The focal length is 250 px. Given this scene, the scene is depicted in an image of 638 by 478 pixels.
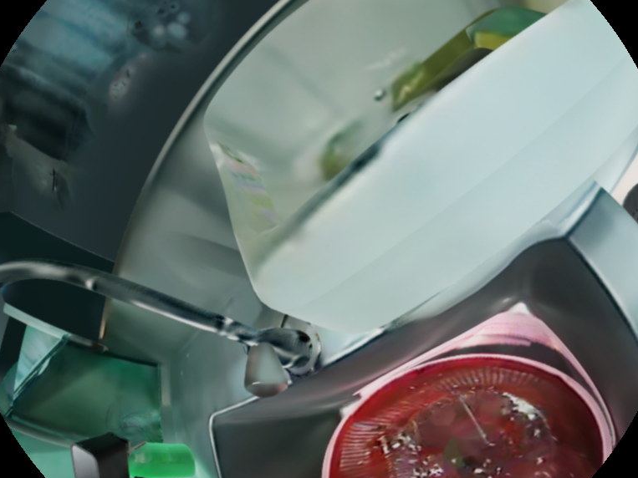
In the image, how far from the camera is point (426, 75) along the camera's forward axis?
18.6 centimetres

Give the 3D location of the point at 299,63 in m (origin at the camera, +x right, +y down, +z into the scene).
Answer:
(-0.015, -0.138, 0.161)

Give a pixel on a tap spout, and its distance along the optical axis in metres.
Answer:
(206, 317), 0.160 metres

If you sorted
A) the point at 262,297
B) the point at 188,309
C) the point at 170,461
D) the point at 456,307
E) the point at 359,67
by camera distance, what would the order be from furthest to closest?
the point at 170,461
the point at 456,307
the point at 359,67
the point at 188,309
the point at 262,297

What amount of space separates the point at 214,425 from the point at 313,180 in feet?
1.220

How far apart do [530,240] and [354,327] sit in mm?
165

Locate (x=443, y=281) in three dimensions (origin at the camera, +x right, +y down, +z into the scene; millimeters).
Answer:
(43, 15, 79)

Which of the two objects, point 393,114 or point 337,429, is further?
point 337,429

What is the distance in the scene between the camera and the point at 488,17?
0.120m

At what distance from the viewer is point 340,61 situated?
0.550ft

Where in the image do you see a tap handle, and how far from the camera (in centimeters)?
(263, 378), 15.3 centimeters

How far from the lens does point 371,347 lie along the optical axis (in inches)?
7.33

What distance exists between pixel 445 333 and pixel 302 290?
252 mm

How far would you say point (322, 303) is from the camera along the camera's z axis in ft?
0.244

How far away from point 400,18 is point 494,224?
0.657 ft

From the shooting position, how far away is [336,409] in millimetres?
462

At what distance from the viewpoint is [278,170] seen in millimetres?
197

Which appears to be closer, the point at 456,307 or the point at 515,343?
the point at 456,307

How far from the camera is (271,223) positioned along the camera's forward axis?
13.1cm
